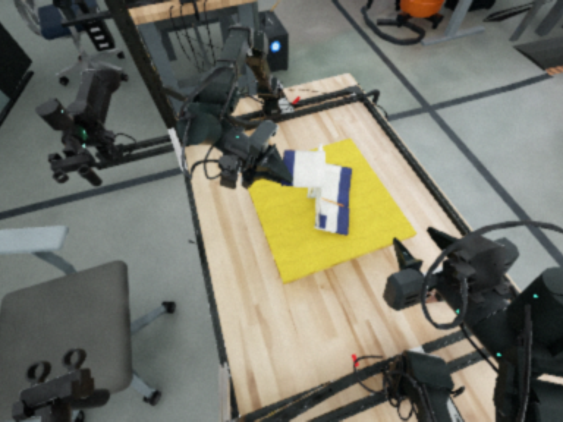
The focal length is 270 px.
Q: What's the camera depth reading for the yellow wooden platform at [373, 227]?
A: 70.7 centimetres.
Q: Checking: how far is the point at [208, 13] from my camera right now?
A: 167.4 centimetres.
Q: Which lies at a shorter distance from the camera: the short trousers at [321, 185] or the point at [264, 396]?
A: The short trousers at [321, 185].
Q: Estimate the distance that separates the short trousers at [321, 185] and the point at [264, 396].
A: 49.4 centimetres.
